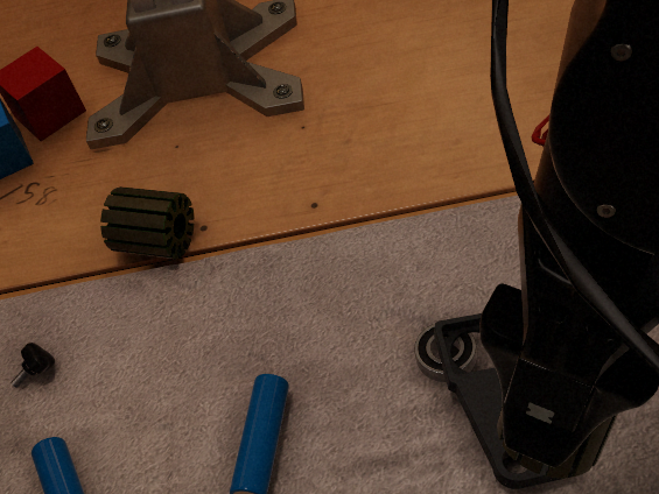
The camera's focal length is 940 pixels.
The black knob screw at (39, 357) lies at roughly 52.1 centimeters from the camera.
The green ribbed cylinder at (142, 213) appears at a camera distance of 55.3 centimeters.
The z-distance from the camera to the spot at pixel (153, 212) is 55.9 centimeters.
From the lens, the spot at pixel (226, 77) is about 65.5 centimeters away.
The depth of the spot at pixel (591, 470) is 44.4 centimeters.
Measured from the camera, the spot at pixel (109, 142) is 65.0 centimeters away.
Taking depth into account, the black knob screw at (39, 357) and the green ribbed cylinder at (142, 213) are 10.1 centimeters apart.
